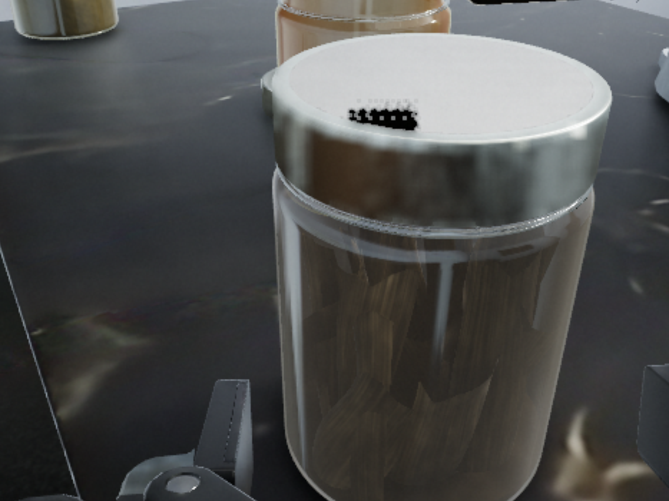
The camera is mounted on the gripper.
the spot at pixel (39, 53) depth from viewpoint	584 mm
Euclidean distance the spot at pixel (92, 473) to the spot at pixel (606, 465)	155 mm
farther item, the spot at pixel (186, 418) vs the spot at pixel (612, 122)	The spot at pixel (612, 122)
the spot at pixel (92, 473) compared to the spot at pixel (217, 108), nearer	The spot at pixel (92, 473)
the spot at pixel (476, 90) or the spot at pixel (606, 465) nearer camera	The spot at pixel (476, 90)
